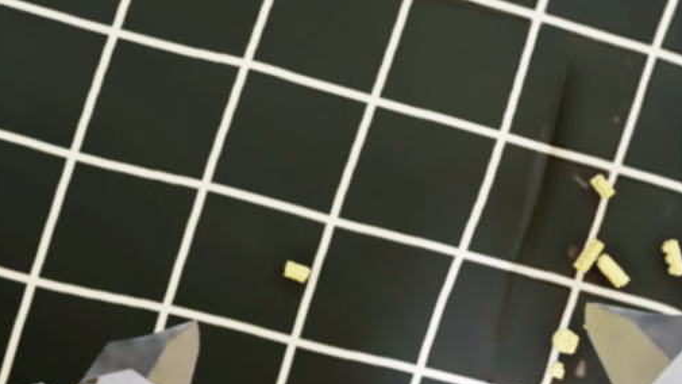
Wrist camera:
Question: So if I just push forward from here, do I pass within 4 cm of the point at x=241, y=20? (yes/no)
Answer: No.

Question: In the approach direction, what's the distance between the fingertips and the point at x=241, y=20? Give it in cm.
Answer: 10.1 cm.

